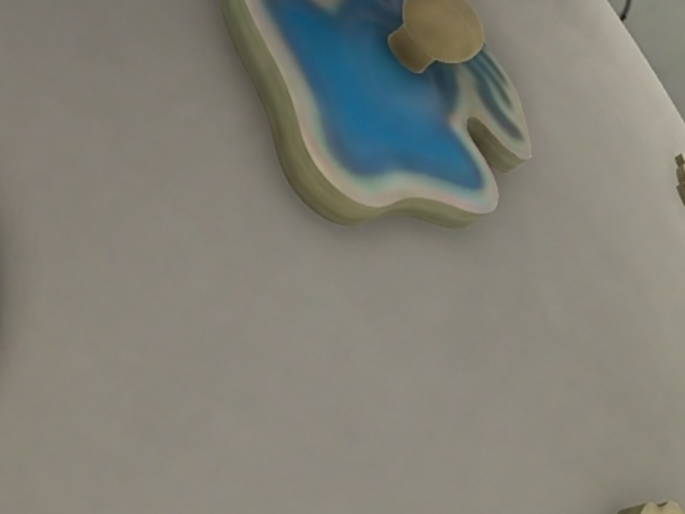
> Is pixel column 530, row 54 more remote from the camera than pixel column 499, row 314?
yes
> How far does the camera sit from pixel column 429, row 224 in cm? Reply in plain English.
6.3 cm from the camera.
> How far does the camera sit from pixel column 401, row 113 in cm? Reply in plain English.
Maybe 6.2 cm.
> dist pixel column 429, row 224 to pixel column 530, row 54 in cm? Reply in plain English.
8.6 cm or so.
> Checking: how far is pixel column 128, row 40 from my camera right now in cm? Reply in plain English.
I'd say 4.5 cm.
> distance from camera to pixel column 388, row 324 in cm? Reply in plain English.
5.2 cm, roughly.
> Estimate how far from the lens pixel column 573, row 308 is. Report lengths in cm. Reply in plain English.
7.8 cm from the camera.
